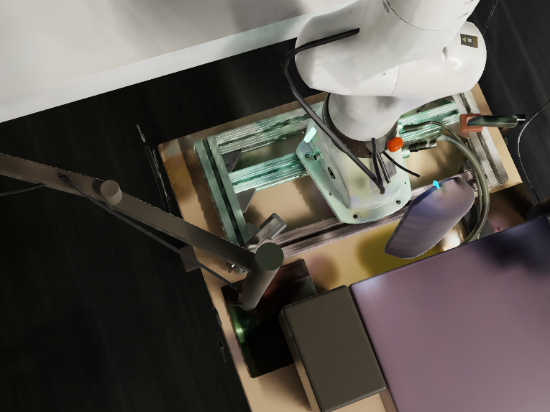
The distance between the lens and the surface at (x=524, y=13) is 262 cm.
The distance from the camera to the surface at (x=484, y=23) is 260 cm.
In this image, the depth of the surface at (x=280, y=12) is roughly 137 cm.
The distance between the lens and the surface at (x=500, y=229) is 144 cm.
Between the surface at (x=374, y=320) and the surface at (x=457, y=26), the nearer to the camera turns out to be the surface at (x=457, y=26).
distance from the surface at (x=500, y=229) to the surface at (x=524, y=13) is roughly 141 cm
The surface at (x=502, y=269) lies at roughly 133 cm from the camera.
The Euclidean distance from the surface at (x=280, y=12) to the surface at (x=502, y=269) measures 57 cm.
